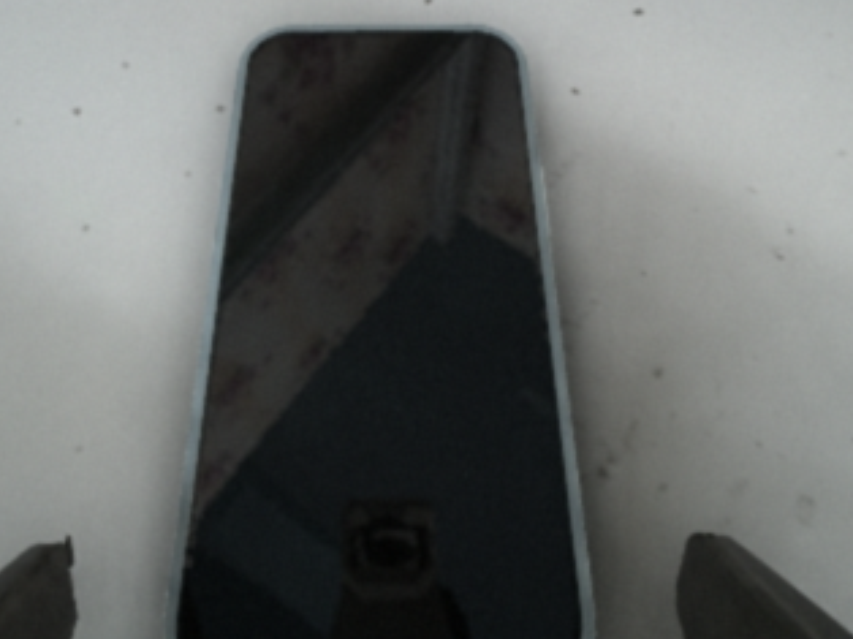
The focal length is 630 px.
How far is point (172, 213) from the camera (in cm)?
15.5
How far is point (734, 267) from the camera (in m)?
0.15
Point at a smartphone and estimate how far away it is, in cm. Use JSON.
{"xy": [452, 523], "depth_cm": 11.6}
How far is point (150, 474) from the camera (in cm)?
12.9
